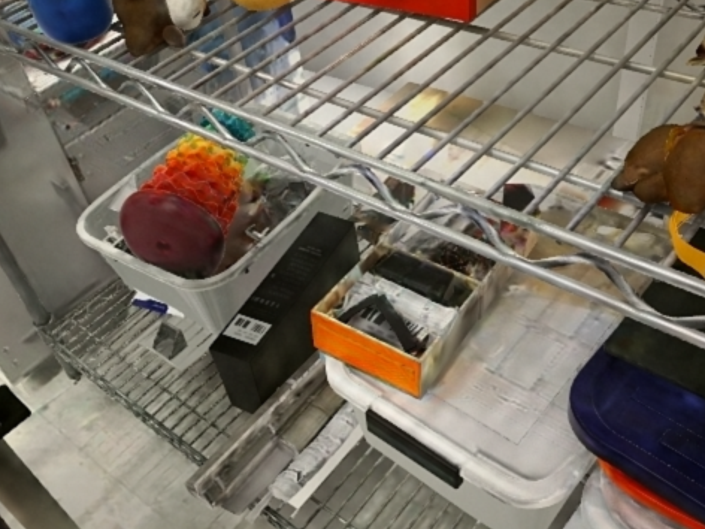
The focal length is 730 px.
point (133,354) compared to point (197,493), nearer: point (197,493)
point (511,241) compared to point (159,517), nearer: point (511,241)
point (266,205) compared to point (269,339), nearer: point (269,339)
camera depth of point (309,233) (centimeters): 102.9
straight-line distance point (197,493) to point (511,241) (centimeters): 46.6
